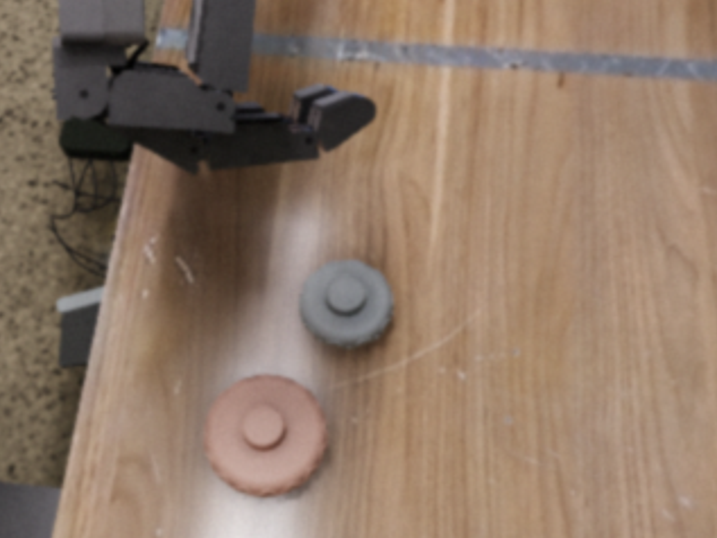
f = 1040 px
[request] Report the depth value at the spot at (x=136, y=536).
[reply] About 61.9 cm
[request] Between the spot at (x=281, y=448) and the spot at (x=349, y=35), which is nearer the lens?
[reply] The spot at (x=281, y=448)
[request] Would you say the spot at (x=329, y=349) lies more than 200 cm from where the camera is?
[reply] No
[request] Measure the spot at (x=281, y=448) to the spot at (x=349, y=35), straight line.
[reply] About 32.6 cm
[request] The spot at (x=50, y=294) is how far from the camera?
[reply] About 164.6 cm
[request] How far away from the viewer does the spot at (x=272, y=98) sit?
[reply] About 75.8 cm
